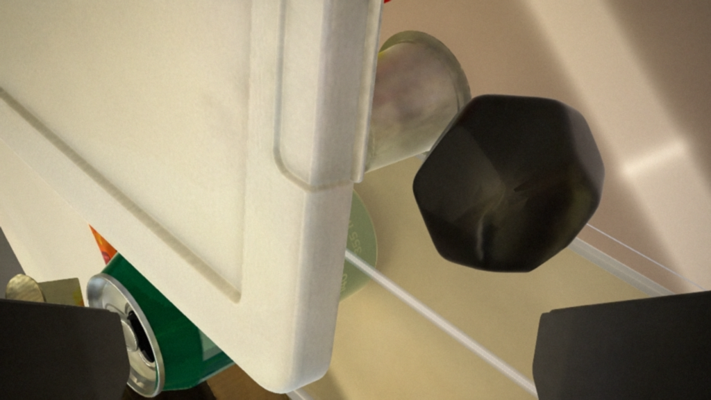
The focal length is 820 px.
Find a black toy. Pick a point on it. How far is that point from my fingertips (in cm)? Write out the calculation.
Where the fingertips would meet: at (330, 339), depth ≈ 11.9 cm
Black toy: at (474, 189), depth ≈ 24.9 cm
Ahead = object depth - fingertip depth = 24.9 - 11.9 = 13.0 cm
Right of the fingertips ≈ 4.0 cm
Down from the fingertips ≈ -2.3 cm
Total distance = √(ahead² + right² + down²) = √(13.0² + 4.0² + (-2.3)²) = 13.8 cm
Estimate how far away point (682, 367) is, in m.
0.070
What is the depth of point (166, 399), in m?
0.586
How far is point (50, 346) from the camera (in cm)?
9.1
